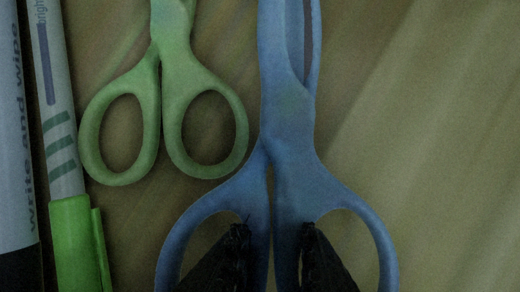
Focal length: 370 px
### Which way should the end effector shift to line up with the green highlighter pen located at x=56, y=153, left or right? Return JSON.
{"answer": "left"}

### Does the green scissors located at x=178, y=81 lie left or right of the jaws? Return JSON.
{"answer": "left"}

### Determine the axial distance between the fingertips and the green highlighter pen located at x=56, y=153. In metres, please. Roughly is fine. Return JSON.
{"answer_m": 0.04}

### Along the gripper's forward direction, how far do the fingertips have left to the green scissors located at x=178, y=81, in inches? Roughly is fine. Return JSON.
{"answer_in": 2}

